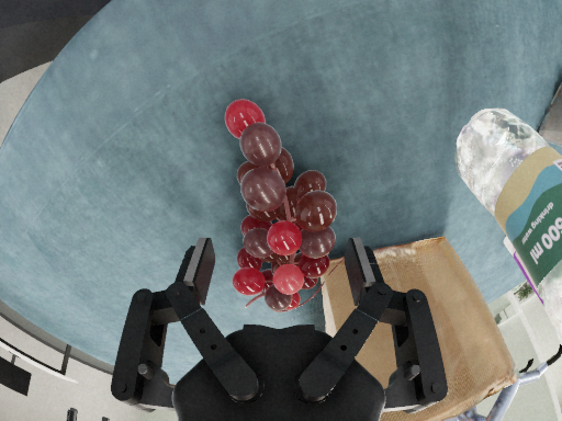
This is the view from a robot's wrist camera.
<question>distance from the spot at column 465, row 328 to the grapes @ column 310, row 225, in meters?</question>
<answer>about 0.154 m</answer>
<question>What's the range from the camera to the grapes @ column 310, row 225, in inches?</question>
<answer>about 4.5 in</answer>
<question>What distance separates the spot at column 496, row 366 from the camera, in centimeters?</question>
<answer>about 10.5 cm</answer>
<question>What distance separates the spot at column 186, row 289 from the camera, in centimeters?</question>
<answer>about 11.1 cm</answer>
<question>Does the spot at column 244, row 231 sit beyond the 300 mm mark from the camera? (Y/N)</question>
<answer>N</answer>
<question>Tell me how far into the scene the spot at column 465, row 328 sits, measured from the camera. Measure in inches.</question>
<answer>about 5.4 in</answer>
